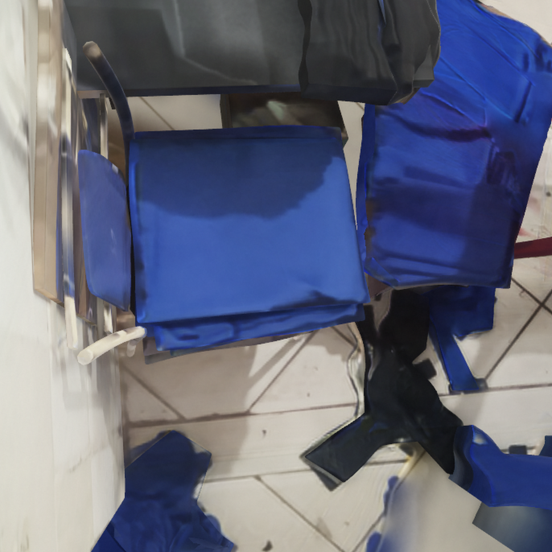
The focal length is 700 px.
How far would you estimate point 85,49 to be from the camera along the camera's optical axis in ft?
2.869

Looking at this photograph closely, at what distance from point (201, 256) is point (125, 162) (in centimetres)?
25.0

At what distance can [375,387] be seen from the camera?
1.684 meters

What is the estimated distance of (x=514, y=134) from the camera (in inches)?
56.77

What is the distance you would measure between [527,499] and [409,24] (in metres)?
0.856

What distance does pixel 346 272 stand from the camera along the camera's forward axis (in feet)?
3.664

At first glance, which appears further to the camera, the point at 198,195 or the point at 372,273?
the point at 372,273

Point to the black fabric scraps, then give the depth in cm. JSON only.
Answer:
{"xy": [406, 404], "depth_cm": 168.1}

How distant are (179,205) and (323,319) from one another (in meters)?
0.294

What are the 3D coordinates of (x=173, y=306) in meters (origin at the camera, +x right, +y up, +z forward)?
(-0.158, -0.047, 1.078)

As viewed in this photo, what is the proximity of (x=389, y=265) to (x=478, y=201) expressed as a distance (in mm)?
218

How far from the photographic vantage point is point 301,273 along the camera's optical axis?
1.107m

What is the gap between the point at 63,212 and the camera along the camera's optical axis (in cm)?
86.1

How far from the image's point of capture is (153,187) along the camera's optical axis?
3.564ft

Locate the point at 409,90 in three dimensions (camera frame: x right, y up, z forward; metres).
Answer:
(0.202, 0.280, 1.056)

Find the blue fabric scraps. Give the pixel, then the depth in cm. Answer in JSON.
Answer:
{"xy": [451, 314], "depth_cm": 174.4}

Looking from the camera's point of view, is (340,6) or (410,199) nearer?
(340,6)

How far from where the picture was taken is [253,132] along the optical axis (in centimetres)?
115.6
